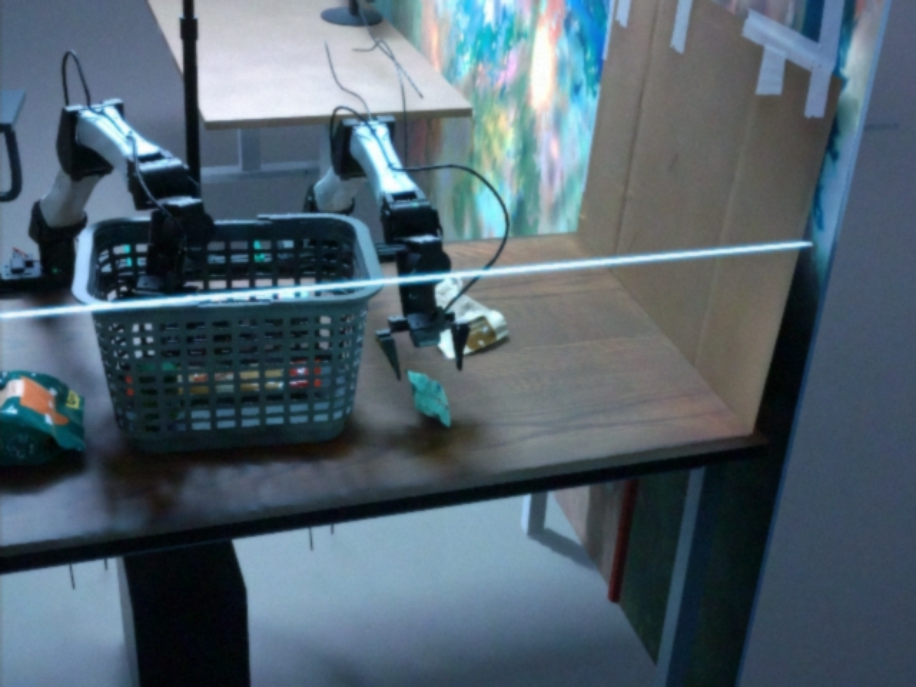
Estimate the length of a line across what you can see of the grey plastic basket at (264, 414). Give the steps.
Actual size ≈ 36.6 cm
Edges: (107, 384), (360, 361)
Apparent size = √((360 − 107)² + (384 − 361)²) = 254 px
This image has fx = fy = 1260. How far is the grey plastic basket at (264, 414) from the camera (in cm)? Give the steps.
Distance from the camera = focal length × actual size / apparent size = 1260 × 36.6 / 254 = 181.6 cm
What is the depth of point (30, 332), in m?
2.185
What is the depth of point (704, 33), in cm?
218.4
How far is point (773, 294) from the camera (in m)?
2.021
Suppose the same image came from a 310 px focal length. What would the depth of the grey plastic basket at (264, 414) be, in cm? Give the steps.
Distance from the camera = focal length × actual size / apparent size = 310 × 36.6 / 254 = 44.7 cm
